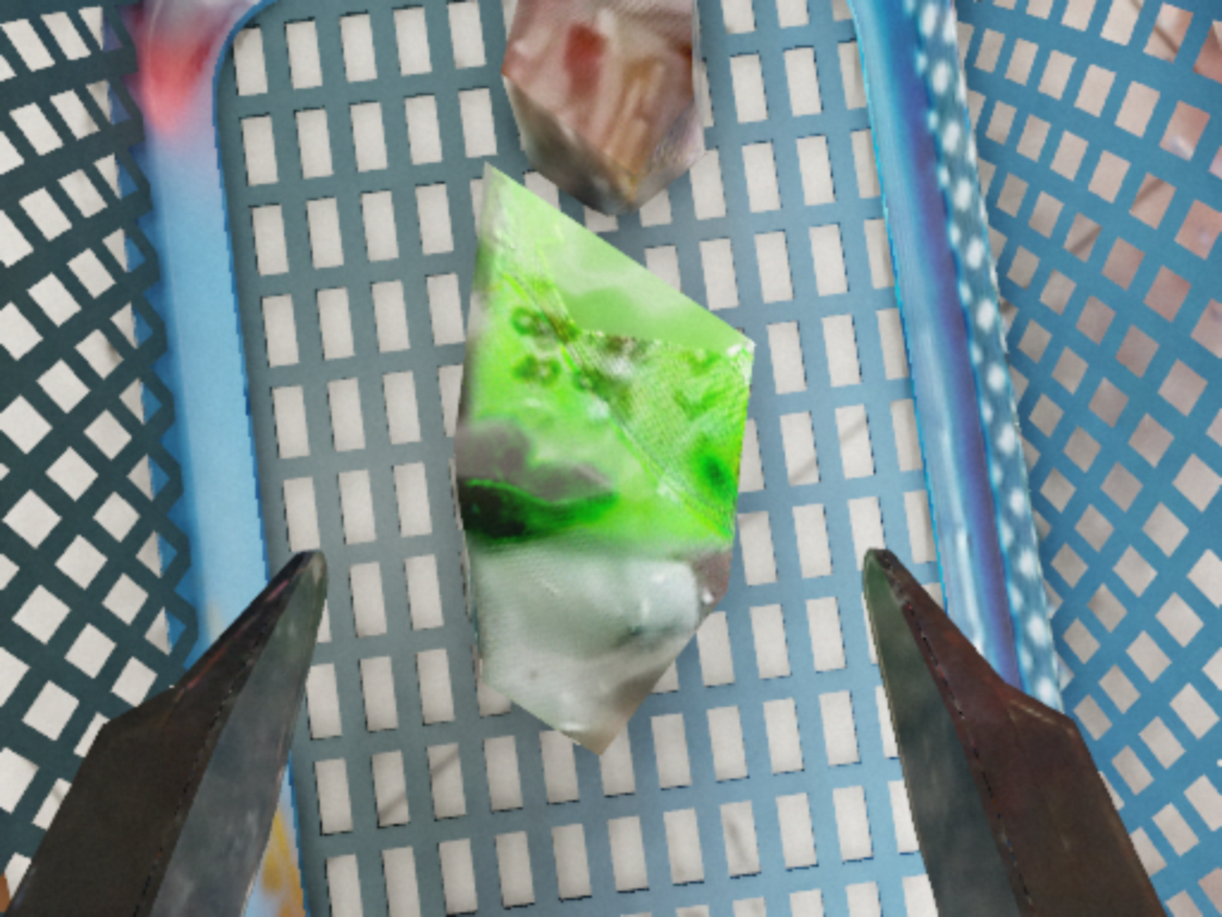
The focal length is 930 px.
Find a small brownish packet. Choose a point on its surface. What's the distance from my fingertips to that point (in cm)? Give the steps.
Where the fingertips would meet: pixel (595, 539), depth ≈ 13.0 cm
Small brownish packet: pixel (588, 108), depth ≈ 24.0 cm
Forward = object depth - fingertip depth = 24.0 - 13.0 = 11.0 cm
Right of the fingertips ≈ -0.4 cm
Down from the fingertips ≈ -10.2 cm
Straight-line distance = sqrt(forward^2 + right^2 + down^2) = sqrt(11.0^2 + (-0.4)^2 + (-10.2)^2) = 15.0 cm
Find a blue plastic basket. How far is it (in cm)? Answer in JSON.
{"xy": [201, 273], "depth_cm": 26.8}
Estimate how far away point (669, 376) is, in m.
0.209
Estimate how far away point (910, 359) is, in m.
0.267
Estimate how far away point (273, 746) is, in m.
0.107
